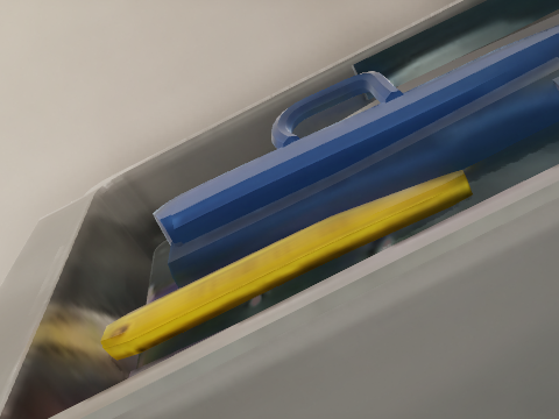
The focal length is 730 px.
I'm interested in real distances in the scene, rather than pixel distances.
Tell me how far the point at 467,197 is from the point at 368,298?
0.058 m

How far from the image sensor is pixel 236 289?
13.8cm

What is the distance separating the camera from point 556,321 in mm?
99

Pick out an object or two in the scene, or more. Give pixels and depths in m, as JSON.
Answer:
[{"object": "yellow utility knife", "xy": [278, 263], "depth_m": 0.139}, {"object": "blue thread snips", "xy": [424, 143], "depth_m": 0.147}]

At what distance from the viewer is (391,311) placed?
9.4 centimetres

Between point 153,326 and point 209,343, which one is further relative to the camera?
point 153,326

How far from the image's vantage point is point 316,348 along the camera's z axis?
94mm

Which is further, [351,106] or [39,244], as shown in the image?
[351,106]

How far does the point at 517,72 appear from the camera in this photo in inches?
5.89

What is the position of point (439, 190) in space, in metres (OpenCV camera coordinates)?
(0.031, -0.004, 0.140)

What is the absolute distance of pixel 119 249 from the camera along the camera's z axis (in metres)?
0.183

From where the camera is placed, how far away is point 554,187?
0.088 meters

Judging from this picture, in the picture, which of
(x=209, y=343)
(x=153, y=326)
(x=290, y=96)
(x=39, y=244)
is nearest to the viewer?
(x=209, y=343)

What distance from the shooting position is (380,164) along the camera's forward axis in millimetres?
148

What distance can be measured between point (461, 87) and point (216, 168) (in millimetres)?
77

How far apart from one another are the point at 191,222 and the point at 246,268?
2.2 cm

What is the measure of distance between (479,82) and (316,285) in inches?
3.05

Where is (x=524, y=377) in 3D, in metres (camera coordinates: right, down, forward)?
(0.034, 0.024, 0.102)
